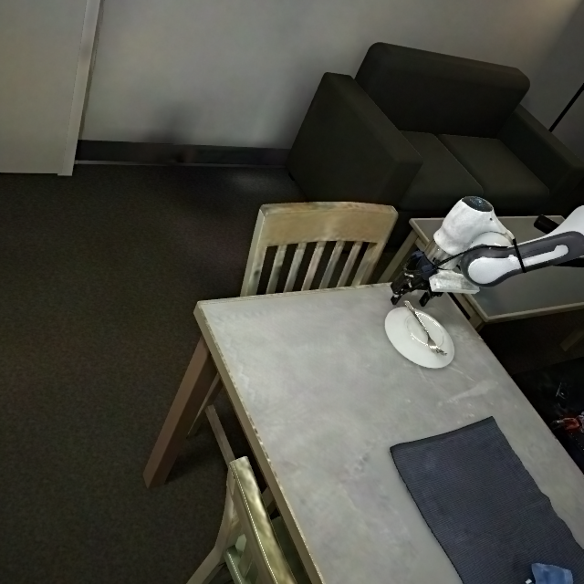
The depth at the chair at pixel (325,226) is 1.58m.
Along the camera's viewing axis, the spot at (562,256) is 1.27m out.
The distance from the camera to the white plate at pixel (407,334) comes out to 1.51m.
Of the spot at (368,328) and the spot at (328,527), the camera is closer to the spot at (328,527).
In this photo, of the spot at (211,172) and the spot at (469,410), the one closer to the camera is the spot at (469,410).
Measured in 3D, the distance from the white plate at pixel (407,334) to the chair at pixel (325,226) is 0.34m.
